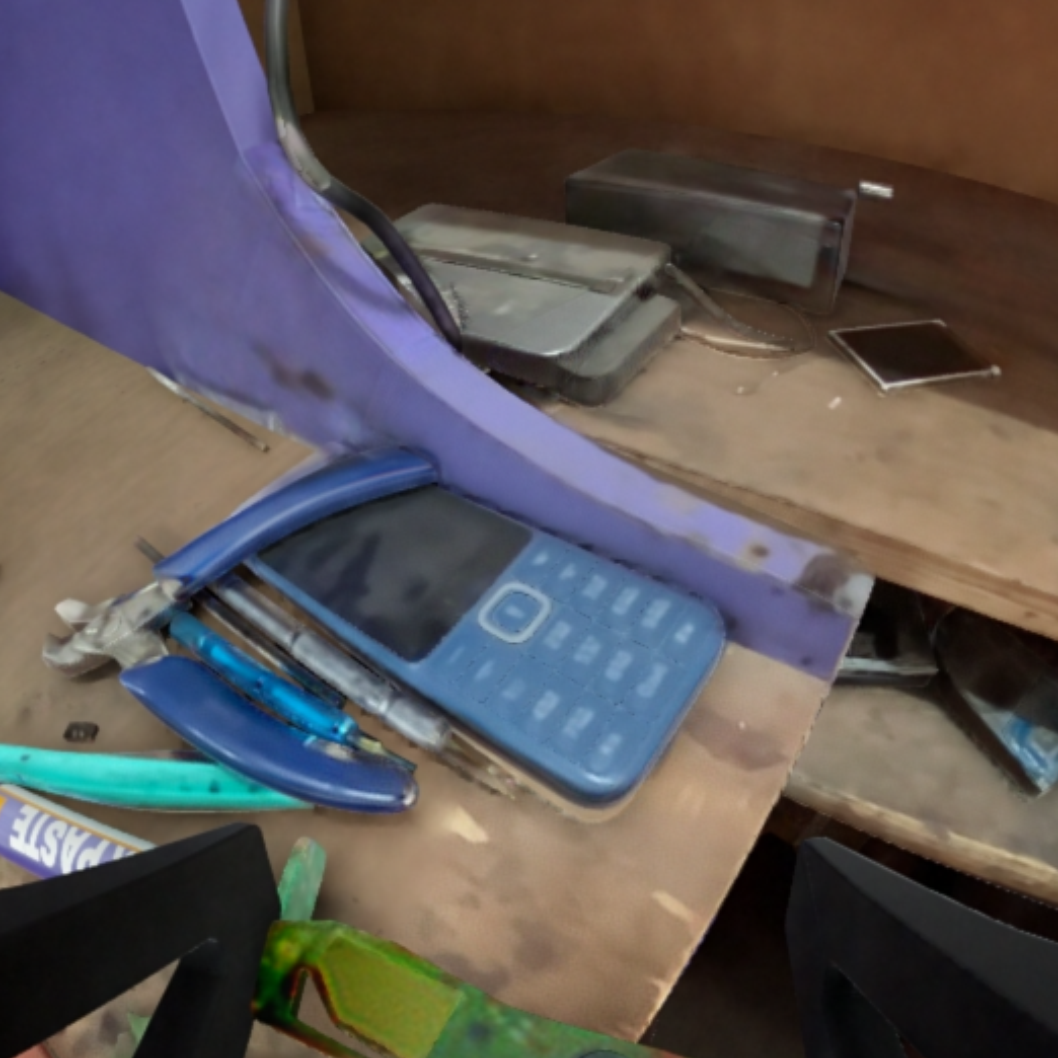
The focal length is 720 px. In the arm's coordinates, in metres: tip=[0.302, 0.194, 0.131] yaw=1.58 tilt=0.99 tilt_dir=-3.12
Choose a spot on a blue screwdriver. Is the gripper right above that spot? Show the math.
Blue screwdriver: at (225, 659)
Going straight down, the gripper lands at: (557, 973)
Gap right in the picture ≈ -0.083 m
Gap up in the picture ≈ 0.066 m
Picture right, in the arm's axes = (cos(yaw), sin(yaw)) = (cos(1.58), sin(1.58)) = (-0.009, 1.000)
Picture up, in the arm's axes = (-sin(yaw), cos(yaw)) = (-1.000, -0.009)
Move = gap right × picture right + gap up × picture up = -0.083 × (-0.009, 1.000) + 0.066 × (-1.000, -0.009) = (-0.065, -0.084) m
Target = tip + move = (0.302, 0.194) + (-0.065, -0.084) = (0.237, 0.110) m
Length of the move = √((-0.065)² + (-0.084)²) = 0.106 m
Lined up (within 0.02 m)? 0.106 ≥ 0.02, so no
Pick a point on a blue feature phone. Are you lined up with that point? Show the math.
Blue feature phone: at (491, 629)
Going straight down, the gripper lands at: (557, 973)
Gap right in the picture ≈ -0.015 m
Gap up in the picture ≈ 0.073 m
Picture right, in the arm's axes = (cos(yaw), sin(yaw)) = (cos(1.58), sin(1.58)) = (-0.009, 1.000)
Picture up, in the arm's axes = (-sin(yaw), cos(yaw)) = (-1.000, -0.009)
Move = gap right × picture right + gap up × picture up = -0.015 × (-0.009, 1.000) + 0.073 × (-1.000, -0.009) = (-0.073, -0.016) m
Target = tip + move = (0.302, 0.194) + (-0.073, -0.016) = (0.229, 0.178) m
Length of the move = √((-0.073)² + (-0.016)²) = 0.075 m
Lined up (within 0.02 m)? 0.075 ≥ 0.02, so no
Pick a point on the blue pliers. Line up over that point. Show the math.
Blue pliers: at (128, 621)
Going straight down, the gripper lands at: (557, 973)
Gap right in the picture ≈ -0.115 m
Gap up in the picture ≈ 0.072 m
Picture right, in the arm's axes = (cos(yaw), sin(yaw)) = (cos(1.58), sin(1.58)) = (-0.009, 1.000)
Picture up, in the arm's axes = (-sin(yaw), cos(yaw)) = (-1.000, -0.009)
Move = gap right × picture right + gap up × picture up = -0.115 × (-0.009, 1.000) + 0.072 × (-1.000, -0.009) = (-0.071, -0.116) m
Target = tip + move = (0.302, 0.194) + (-0.071, -0.116) = (0.231, 0.078) m
Length of the move = √((-0.071)² + (-0.116)²) = 0.136 m
Lined up already (within 0.02 m)? 0.136 ≥ 0.02, so no
